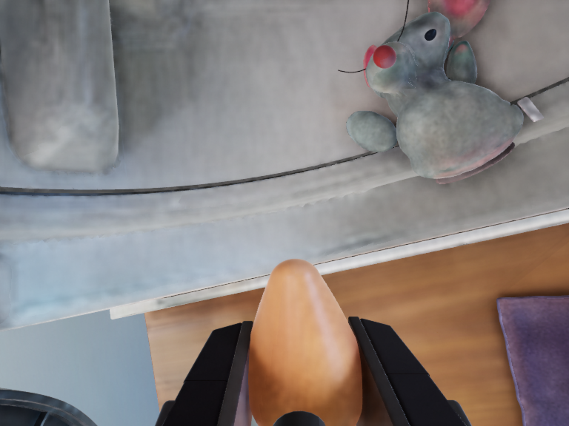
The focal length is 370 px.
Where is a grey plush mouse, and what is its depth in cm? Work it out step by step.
Pixel: (436, 129)
Opposite edges: (405, 19), (452, 182)
Apparent span = sqrt((452 - 405)**2 + (182 - 19)**2) = 170 px
Actual span ~ 6.1 cm
Depth = focal length * actual span / apparent span = 370 * 6.1 / 170 = 13.3 cm
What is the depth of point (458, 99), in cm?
12.3
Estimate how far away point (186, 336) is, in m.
0.290
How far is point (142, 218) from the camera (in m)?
0.140
